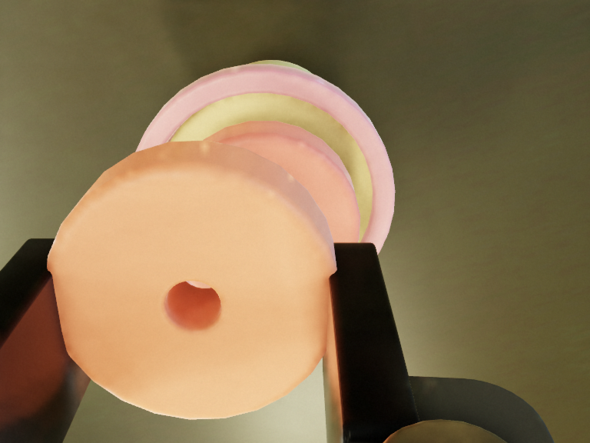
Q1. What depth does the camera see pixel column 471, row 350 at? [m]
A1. 0.213 m

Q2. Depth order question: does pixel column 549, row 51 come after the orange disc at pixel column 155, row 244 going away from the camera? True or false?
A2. True

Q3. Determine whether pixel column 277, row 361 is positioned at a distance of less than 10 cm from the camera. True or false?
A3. True

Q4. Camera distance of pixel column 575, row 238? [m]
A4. 0.197 m

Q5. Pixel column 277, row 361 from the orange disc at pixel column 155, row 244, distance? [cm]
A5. 2.2 cm

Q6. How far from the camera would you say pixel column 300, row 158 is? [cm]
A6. 11.5 cm

